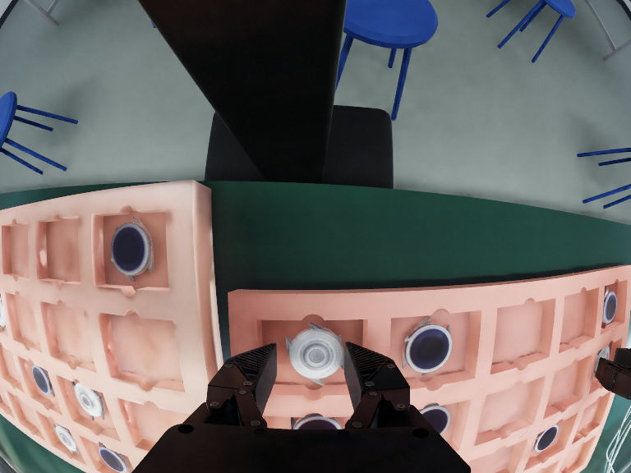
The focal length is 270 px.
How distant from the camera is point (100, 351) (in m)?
0.169

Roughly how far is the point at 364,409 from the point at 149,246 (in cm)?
18.0

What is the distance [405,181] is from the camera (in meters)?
0.974

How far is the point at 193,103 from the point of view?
98.7cm

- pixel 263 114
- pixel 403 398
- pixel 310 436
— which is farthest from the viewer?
pixel 263 114

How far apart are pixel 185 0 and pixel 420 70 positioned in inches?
46.75

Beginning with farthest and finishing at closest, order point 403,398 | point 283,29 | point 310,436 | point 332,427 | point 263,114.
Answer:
point 263,114
point 332,427
point 283,29
point 403,398
point 310,436

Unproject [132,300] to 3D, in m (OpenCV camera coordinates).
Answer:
(-0.138, 0.049, 0.171)

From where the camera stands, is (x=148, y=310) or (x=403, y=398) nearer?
(x=403, y=398)

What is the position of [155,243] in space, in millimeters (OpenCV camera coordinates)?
(-125, 5, 188)

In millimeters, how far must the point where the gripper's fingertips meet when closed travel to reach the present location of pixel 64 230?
262

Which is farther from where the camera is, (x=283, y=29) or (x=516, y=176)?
(x=516, y=176)

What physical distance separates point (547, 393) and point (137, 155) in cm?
139.4

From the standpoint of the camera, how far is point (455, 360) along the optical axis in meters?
0.200

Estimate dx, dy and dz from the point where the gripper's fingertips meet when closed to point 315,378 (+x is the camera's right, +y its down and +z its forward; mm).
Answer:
(3, 20, 2)

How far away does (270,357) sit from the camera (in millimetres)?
161

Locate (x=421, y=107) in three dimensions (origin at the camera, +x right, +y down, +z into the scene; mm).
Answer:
(437, -532, 987)

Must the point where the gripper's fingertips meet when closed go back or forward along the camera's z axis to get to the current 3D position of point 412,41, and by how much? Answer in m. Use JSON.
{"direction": "forward", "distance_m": 0.338}

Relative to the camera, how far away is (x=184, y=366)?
169 mm

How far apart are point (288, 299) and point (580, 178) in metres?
1.724

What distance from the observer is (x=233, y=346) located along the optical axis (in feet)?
0.600

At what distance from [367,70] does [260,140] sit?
0.877 meters

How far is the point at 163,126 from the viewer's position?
0.983 metres

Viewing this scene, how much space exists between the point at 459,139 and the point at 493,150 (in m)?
0.180

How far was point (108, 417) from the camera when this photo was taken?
0.183 meters

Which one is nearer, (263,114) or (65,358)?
(65,358)

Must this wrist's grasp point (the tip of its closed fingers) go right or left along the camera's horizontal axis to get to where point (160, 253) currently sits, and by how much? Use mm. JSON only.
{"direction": "left", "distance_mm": 116}
